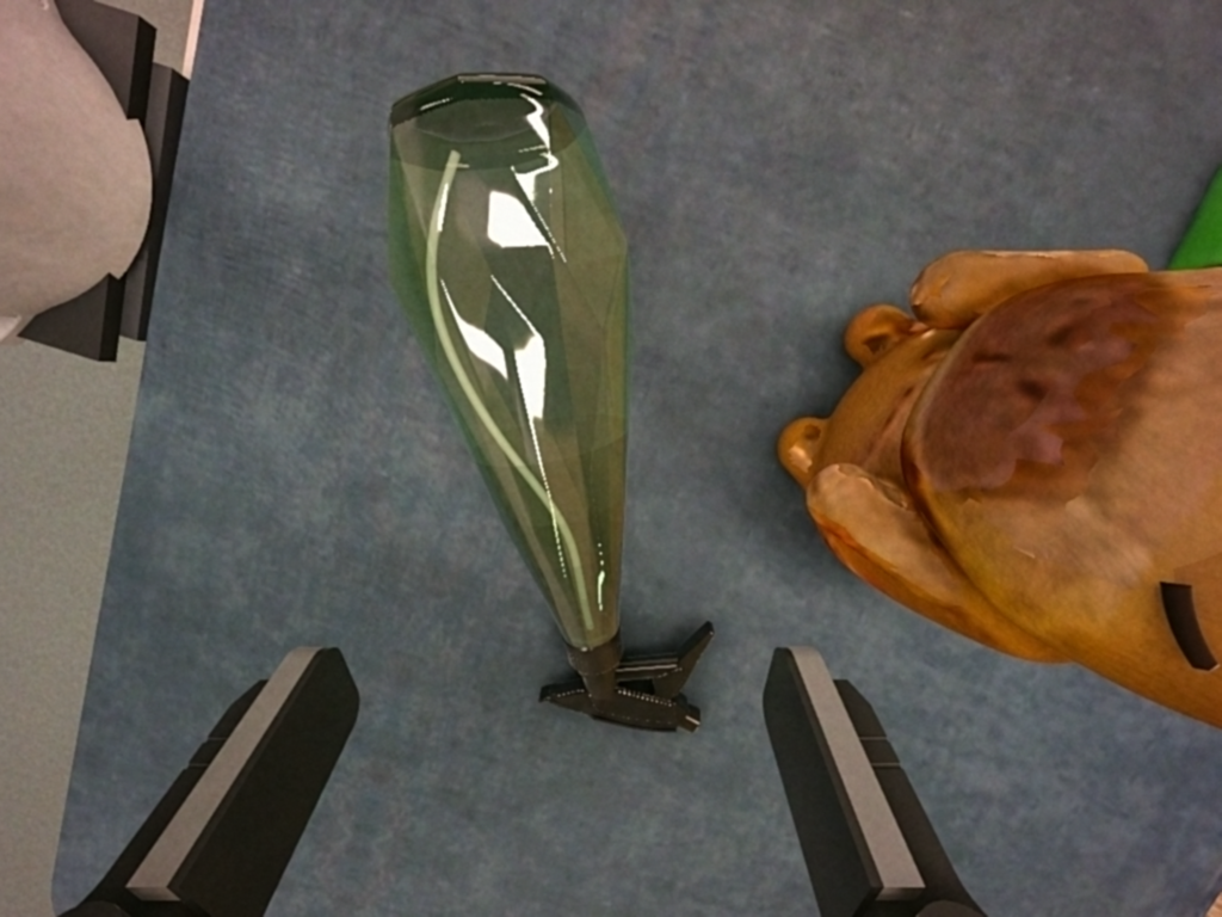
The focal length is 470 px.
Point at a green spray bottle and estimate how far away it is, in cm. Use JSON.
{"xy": [507, 299], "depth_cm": 15.6}
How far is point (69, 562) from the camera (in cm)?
109.8
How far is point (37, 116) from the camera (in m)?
0.202
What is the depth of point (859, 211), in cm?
23.3
